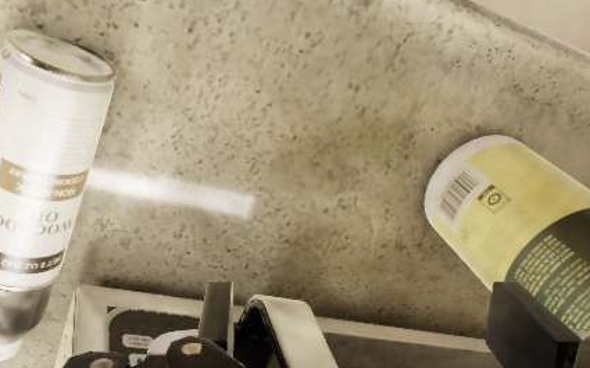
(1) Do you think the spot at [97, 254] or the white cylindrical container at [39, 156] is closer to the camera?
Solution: the white cylindrical container at [39, 156]
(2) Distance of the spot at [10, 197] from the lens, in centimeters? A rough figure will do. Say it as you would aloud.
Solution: twenty-six centimetres
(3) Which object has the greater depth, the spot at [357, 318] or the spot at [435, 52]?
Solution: the spot at [357, 318]
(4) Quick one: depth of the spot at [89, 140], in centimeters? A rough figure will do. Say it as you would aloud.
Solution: twenty-six centimetres
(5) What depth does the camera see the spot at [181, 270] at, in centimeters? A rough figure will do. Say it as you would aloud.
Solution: thirty-seven centimetres
